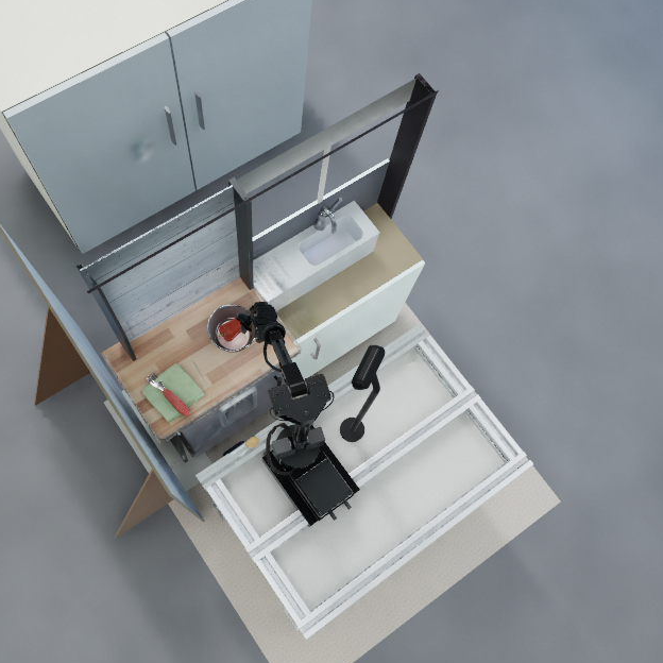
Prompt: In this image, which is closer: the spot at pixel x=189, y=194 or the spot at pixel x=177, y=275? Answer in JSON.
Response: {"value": "spot at pixel x=177, y=275"}

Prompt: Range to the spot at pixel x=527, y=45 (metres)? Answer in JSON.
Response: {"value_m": 2.66}

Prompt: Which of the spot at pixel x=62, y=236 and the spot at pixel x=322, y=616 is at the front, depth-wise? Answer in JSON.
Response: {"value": "spot at pixel x=322, y=616"}

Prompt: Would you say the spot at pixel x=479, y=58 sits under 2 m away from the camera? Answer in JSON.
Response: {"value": false}

